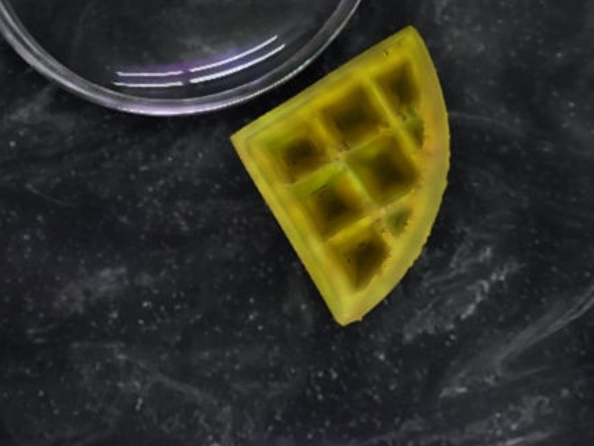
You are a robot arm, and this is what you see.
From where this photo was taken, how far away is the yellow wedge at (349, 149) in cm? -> 25.9 cm
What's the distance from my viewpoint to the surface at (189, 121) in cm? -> 29.9 cm
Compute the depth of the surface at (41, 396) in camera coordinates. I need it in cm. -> 30.4 cm
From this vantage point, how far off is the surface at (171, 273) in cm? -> 29.9 cm
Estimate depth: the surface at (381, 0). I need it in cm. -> 29.2 cm
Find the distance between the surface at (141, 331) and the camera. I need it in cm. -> 30.1 cm
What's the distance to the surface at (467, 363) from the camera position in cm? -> 28.9 cm
